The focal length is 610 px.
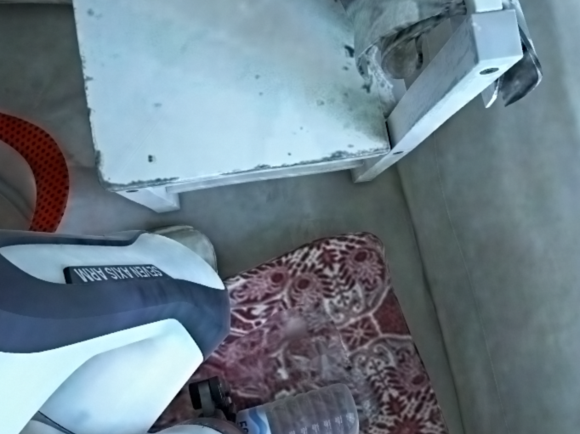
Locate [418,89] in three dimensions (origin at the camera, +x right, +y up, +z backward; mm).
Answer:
(97, 95, -447)

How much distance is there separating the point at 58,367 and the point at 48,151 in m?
0.508

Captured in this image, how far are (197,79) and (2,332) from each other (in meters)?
0.398

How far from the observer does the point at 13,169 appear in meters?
0.757

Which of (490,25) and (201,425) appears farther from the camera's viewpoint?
(201,425)

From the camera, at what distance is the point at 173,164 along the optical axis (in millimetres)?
562

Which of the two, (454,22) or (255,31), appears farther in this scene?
(255,31)

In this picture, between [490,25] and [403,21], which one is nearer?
[490,25]

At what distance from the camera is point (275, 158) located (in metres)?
0.566

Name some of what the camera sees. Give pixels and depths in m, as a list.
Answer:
- clear plastic bottle [329, 416]: 0.630 m
- white chair [220, 76]: 0.572 m

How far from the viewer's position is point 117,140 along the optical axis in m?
0.563

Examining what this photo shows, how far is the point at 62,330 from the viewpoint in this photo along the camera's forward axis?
0.752 ft

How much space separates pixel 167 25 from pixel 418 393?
0.470 m

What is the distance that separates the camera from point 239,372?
683 mm

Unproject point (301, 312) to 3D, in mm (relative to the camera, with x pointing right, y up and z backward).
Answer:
(15, -109, -703)

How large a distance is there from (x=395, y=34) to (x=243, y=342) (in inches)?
16.00

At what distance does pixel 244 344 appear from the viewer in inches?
26.93

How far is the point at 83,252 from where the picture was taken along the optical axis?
29.3 cm
